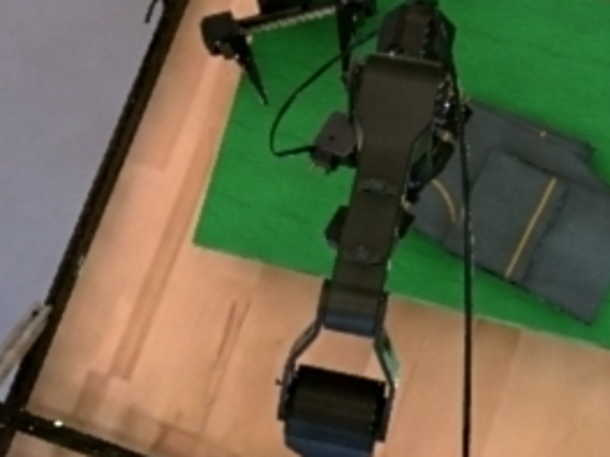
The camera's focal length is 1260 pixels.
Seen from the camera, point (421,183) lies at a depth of 111.6cm.
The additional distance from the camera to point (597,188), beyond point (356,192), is 31.6cm.
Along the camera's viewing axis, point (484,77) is 130.2cm out.
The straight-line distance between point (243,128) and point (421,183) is 25.9cm.
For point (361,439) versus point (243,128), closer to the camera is point (361,439).
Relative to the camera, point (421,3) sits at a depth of 105.5cm.
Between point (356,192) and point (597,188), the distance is 40.3cm.
